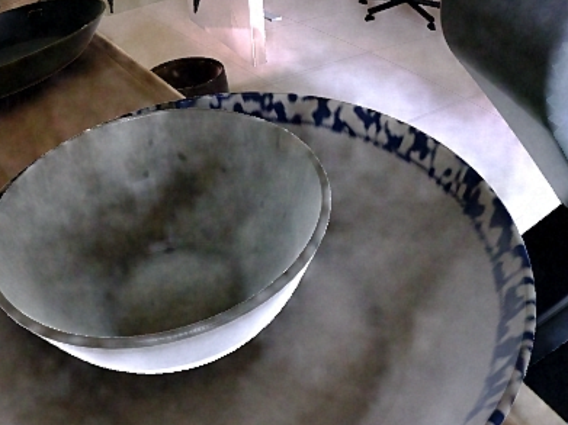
Estimate how far from the lens pixel (58, 367) is. Reply in plain English.

The z-distance from the camera to pixel (58, 367) is 15.5 centimetres.

I want to know how far the small bowl at (134, 282) is from the camera. Reply in plain English.

The depth of the small bowl at (134, 282) is 18.7 centimetres.

Measure how far pixel (79, 6) and the small bowl at (134, 282) are from each other. Reply in plain English.

The direct distance between pixel (79, 6) and the small bowl at (134, 282) works out to 40.6 centimetres.

